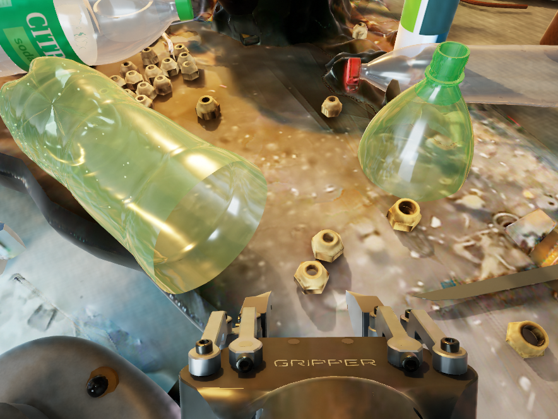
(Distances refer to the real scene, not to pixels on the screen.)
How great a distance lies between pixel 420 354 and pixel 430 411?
2.0 centimetres

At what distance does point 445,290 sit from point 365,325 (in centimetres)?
13.8

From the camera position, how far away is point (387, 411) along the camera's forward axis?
74mm

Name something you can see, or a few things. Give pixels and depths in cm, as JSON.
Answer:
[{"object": "green plastic bottle", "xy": [163, 167], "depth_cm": 22.6}, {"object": "large brass nut", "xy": [516, 339], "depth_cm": 25.2}]

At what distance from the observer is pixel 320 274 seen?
0.885 feet

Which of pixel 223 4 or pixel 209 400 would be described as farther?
pixel 223 4

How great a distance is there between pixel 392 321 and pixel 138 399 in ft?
2.412

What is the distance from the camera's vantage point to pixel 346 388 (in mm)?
79

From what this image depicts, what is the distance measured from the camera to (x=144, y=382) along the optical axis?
74.8cm

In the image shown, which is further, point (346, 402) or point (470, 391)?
point (470, 391)

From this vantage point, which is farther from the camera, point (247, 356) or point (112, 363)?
point (112, 363)

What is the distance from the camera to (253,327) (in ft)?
0.428

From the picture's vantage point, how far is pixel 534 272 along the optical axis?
0.282 m

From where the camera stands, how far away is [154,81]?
1.428 ft

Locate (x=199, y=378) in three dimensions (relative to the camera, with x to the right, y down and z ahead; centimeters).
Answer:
(-2.4, 5.2, 10.8)

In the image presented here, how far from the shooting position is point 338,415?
70 millimetres

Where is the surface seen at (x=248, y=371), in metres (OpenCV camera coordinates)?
(-0.009, 0.050, 0.109)

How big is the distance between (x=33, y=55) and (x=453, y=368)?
514 millimetres
